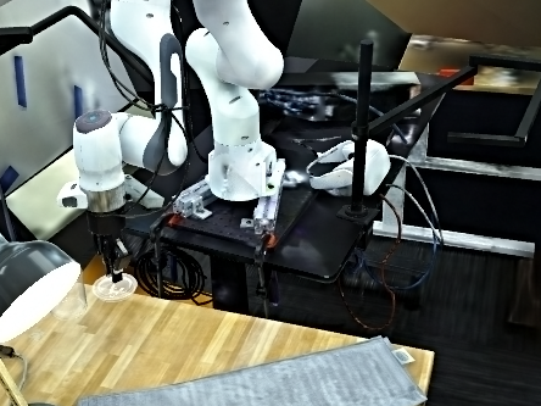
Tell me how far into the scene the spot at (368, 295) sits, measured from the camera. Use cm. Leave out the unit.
288

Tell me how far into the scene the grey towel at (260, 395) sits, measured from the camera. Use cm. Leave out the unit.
145

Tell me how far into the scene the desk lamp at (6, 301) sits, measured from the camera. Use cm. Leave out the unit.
98

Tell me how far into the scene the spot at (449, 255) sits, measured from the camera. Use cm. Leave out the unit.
308

